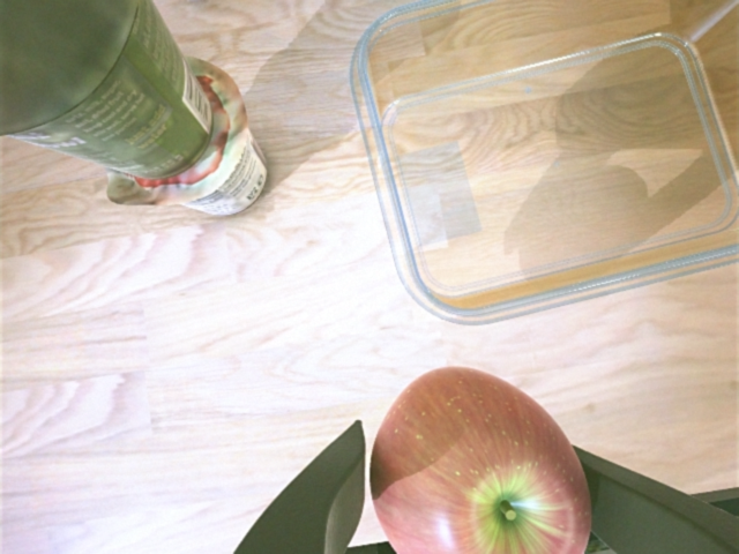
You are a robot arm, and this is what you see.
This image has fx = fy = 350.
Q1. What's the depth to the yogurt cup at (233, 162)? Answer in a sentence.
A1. The yogurt cup at (233, 162) is at a depth of 19.8 centimeters.

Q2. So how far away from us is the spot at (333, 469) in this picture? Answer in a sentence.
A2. The distance from the camera to the spot at (333, 469) comes out to 10.1 centimeters.

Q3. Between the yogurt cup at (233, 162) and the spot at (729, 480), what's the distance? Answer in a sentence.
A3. The distance of the yogurt cup at (233, 162) from the spot at (729, 480) is about 39.1 centimeters.

